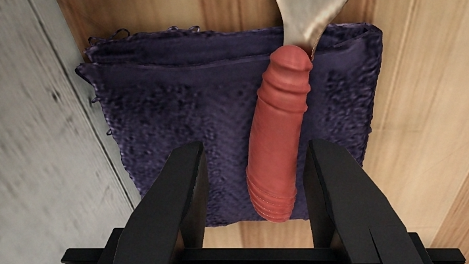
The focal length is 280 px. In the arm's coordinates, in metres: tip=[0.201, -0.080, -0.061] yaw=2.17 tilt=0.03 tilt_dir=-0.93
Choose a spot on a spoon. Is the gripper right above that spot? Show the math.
Spoon: pixel (302, 17)
Going straight down, the gripper lands at: (259, 157)
Error right in the picture ≈ 0.012 m
Error up in the picture ≈ 0.048 m
Picture right, in the arm's axes = (cos(yaw), sin(yaw)) = (cos(2.17), sin(2.17)) = (-0.564, 0.826)
Picture up, in the arm's axes = (-sin(yaw), cos(yaw)) = (-0.826, -0.564)
Move = error right × picture right + error up × picture up = 0.012 × (-0.564, 0.826) + 0.048 × (-0.826, -0.564) = (-0.046, -0.017) m
Target = tip + move = (0.201, -0.080) + (-0.046, -0.017) = (0.155, -0.097) m
Distance to move = √((-0.046)² + (-0.017)²) = 0.049 m
Lined up (within 0.02 m)? 0.049 ≥ 0.02, so no
